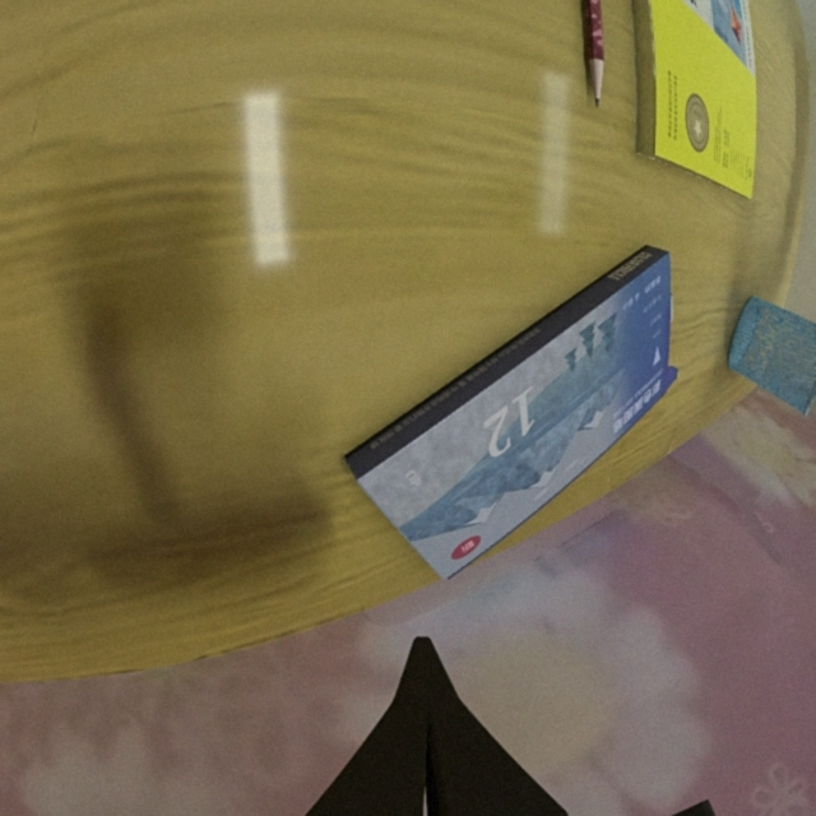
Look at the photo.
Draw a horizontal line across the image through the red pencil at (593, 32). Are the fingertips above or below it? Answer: Below
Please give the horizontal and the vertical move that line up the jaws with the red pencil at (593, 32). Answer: Right: 7.0 centimetres, up: 22.0 centimetres
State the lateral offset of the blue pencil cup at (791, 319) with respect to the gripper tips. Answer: Right: 34.8 centimetres
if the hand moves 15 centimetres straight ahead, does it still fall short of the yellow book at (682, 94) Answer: No
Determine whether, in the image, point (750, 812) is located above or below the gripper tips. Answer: Below
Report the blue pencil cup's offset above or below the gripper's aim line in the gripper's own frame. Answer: Up: 11.0 centimetres
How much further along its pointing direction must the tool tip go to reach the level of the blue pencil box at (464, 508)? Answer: 7.1 centimetres
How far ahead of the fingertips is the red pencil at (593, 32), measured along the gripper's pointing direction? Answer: 5.5 centimetres
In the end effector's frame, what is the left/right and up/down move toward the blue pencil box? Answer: Right: 2.1 centimetres, up: 0.9 centimetres
